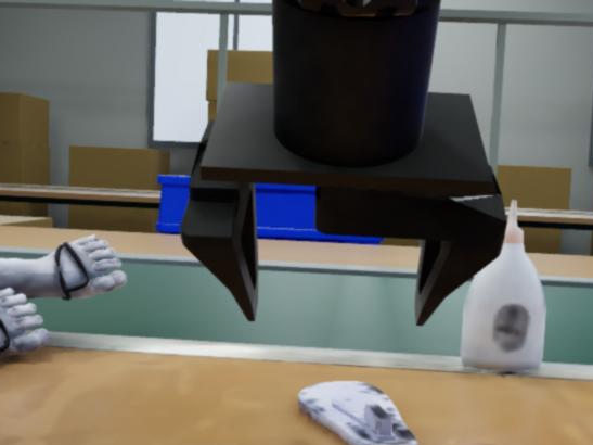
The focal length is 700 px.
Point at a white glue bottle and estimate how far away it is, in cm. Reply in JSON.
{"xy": [510, 319], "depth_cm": 44.1}
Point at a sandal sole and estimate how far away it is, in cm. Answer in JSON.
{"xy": [337, 402], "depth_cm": 35.0}
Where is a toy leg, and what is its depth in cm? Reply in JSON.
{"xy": [87, 255], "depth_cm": 47.4}
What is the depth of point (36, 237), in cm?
116.8
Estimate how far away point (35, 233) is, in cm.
122.3
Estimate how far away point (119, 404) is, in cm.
35.6
